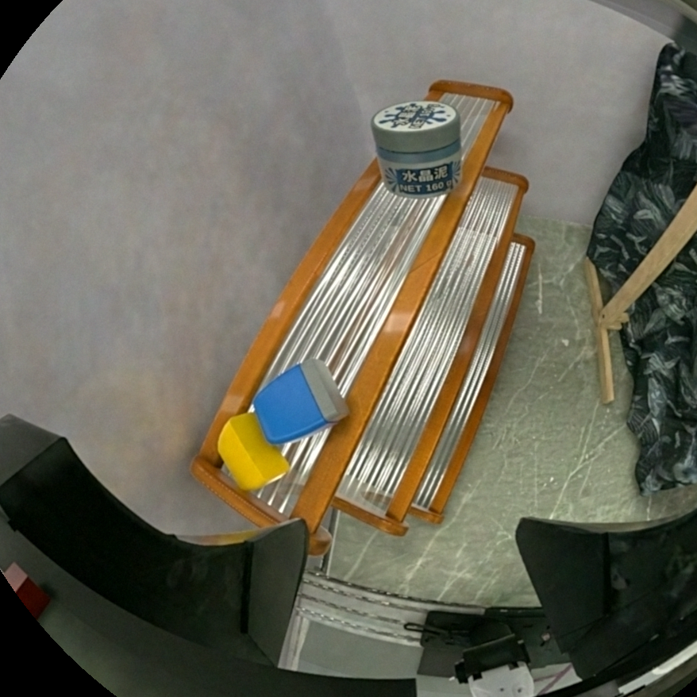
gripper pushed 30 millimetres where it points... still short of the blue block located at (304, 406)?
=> Yes.
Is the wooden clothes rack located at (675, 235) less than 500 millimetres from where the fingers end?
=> Yes.
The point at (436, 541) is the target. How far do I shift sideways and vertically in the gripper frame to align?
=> Right: 50 millimetres, down: 300 millimetres.
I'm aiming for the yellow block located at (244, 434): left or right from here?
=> Left.
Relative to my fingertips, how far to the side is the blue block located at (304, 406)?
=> Left: 61 millimetres.
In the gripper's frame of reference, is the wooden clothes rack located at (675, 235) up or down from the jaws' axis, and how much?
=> Up: 132 millimetres.
